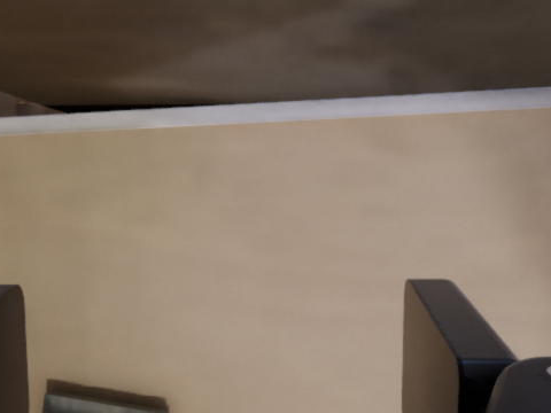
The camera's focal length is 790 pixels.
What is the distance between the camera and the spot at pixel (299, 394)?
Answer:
28.3 cm
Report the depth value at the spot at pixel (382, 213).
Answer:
28.0 cm
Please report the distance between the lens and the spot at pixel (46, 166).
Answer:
30.6 cm
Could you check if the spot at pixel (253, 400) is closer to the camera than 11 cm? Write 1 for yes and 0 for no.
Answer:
0
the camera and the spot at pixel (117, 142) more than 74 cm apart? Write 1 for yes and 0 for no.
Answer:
0
